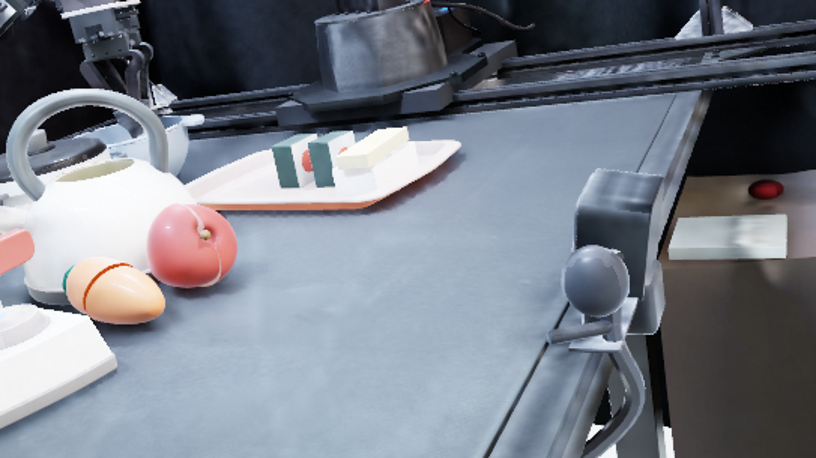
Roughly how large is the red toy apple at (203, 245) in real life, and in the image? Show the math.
True span ~ 5.3 cm
Edge pixels: (145, 245), (237, 245)
Span in pixels = 237 - 145 = 92 px
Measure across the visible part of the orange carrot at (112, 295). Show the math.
True span ~ 3.5 cm
Edge pixels: (105, 322), (122, 261)
Span in pixels = sqrt((122 - 105)**2 + (322 - 261)**2) = 63 px
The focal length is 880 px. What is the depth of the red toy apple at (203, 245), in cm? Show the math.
Distance = focal length * true span / span in pixels = 880 * 5.3 / 92 = 50.7 cm
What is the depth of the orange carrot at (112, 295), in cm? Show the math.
Distance = focal length * true span / span in pixels = 880 * 3.5 / 63 = 48.9 cm
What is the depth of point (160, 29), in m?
1.245
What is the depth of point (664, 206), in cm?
55.0
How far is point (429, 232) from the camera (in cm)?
54.4
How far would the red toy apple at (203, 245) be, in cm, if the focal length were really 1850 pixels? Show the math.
Distance = focal length * true span / span in pixels = 1850 * 5.3 / 92 = 106.6 cm
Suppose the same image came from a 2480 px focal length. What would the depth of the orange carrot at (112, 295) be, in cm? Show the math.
Distance = focal length * true span / span in pixels = 2480 * 3.5 / 63 = 137.8 cm
